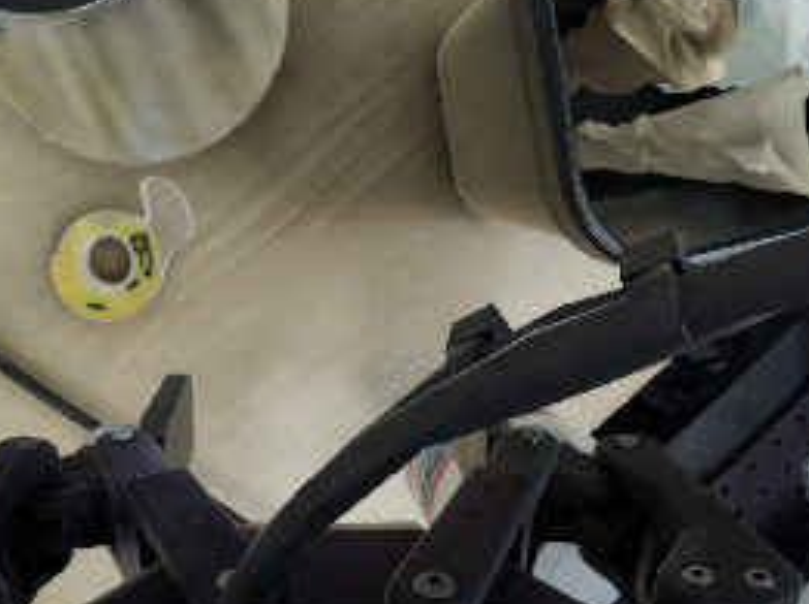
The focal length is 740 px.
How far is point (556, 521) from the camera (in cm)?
13.4
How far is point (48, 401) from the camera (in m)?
0.34
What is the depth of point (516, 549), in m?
0.12
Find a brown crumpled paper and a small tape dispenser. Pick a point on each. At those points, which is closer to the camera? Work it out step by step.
Brown crumpled paper: at (677, 26), depth ≈ 24.1 cm
Small tape dispenser: at (75, 271), depth ≈ 33.8 cm
Depths: 24.1 < 33.8
Closer: brown crumpled paper
